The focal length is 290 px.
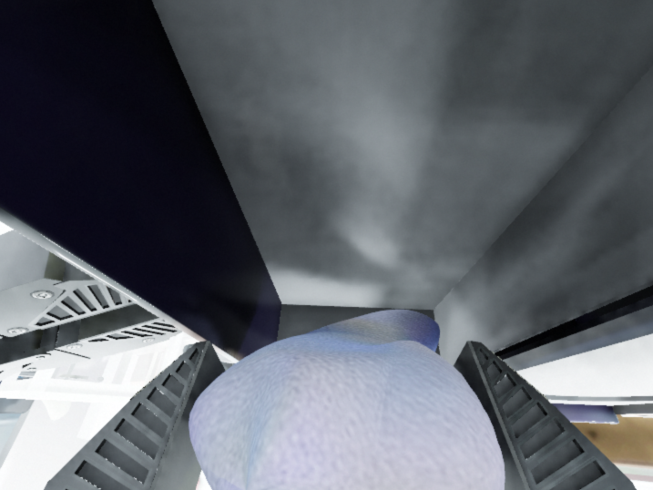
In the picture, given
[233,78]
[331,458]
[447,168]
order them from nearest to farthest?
[331,458] < [233,78] < [447,168]

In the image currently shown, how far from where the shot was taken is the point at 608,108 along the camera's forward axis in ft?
0.270

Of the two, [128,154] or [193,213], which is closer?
[128,154]

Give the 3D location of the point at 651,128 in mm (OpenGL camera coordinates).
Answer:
(84, 30, -71)

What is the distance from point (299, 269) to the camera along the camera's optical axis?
0.183 m

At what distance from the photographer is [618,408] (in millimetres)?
193

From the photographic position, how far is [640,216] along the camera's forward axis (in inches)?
2.88

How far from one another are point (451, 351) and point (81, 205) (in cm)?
20.9

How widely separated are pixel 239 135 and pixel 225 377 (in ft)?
0.252

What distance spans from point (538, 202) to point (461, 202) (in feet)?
0.095

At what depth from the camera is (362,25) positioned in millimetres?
69

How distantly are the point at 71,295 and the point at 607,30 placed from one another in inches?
6.77

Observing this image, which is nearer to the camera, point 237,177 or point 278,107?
point 278,107

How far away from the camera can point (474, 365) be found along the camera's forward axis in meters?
0.087

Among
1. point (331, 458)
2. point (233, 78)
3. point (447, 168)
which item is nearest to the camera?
point (331, 458)

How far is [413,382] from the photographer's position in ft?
0.242

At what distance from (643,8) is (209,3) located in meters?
0.100

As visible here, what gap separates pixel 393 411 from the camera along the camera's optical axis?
65mm

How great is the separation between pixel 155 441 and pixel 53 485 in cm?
2.1

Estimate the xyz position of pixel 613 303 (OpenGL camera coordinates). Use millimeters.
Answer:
(207, -42, -199)

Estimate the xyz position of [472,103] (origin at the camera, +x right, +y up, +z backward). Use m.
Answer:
(0.044, 0.042, -0.084)

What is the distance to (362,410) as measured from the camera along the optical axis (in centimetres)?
6.2
